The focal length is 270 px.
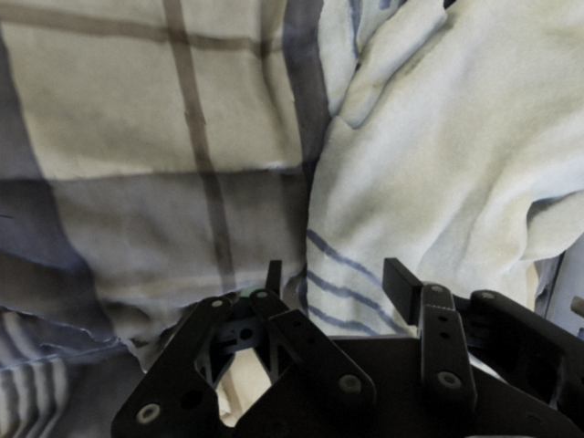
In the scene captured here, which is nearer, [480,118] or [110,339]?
[110,339]

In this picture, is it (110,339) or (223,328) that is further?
(110,339)

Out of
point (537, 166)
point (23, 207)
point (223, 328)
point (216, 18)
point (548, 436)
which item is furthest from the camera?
point (537, 166)

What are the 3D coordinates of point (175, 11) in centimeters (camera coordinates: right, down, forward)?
(-6.7, -11.9, 15.5)

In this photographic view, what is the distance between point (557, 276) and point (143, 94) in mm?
520

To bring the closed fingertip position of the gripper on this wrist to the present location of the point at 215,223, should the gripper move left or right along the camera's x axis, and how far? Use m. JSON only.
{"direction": "left", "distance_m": 0.074}

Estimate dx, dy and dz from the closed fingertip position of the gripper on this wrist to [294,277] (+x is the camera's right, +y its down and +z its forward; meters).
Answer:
(-0.022, 0.015, 0.047)

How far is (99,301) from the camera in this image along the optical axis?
168mm

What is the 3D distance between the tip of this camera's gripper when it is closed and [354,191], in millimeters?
56

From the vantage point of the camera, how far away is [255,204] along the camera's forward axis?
0.176m

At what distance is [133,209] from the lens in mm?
156

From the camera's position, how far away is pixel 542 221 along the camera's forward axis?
0.720 feet

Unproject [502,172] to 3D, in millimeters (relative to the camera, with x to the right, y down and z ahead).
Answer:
(146, -33, 187)

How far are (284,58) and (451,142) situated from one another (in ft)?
0.436

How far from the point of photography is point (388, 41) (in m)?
0.166

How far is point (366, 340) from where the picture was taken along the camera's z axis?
92 millimetres

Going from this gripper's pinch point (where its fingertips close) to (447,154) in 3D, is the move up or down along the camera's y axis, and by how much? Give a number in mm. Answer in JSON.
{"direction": "up", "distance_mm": 79}

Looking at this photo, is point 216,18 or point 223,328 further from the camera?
point 216,18

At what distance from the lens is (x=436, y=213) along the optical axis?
0.189m

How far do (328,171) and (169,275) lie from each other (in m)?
0.126

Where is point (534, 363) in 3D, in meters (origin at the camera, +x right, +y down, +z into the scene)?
(0.084, 0.050, 0.094)

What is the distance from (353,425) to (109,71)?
0.621ft

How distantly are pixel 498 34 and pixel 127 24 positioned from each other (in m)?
0.234

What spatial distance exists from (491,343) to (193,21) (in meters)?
0.225

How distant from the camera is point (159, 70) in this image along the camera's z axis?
154 mm

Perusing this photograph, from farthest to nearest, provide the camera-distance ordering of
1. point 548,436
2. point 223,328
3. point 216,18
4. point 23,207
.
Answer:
1. point 216,18
2. point 23,207
3. point 223,328
4. point 548,436

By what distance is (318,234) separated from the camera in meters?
0.184
